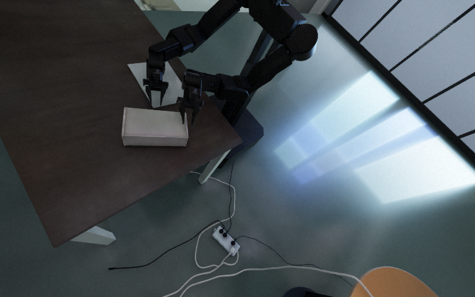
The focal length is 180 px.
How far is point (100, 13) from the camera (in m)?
1.029
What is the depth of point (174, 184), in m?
1.474
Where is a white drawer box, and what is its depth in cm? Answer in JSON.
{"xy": [171, 124], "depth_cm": 79.0}
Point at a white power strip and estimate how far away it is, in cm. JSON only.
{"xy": [230, 245], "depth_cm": 139.0}
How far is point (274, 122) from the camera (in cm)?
229.4
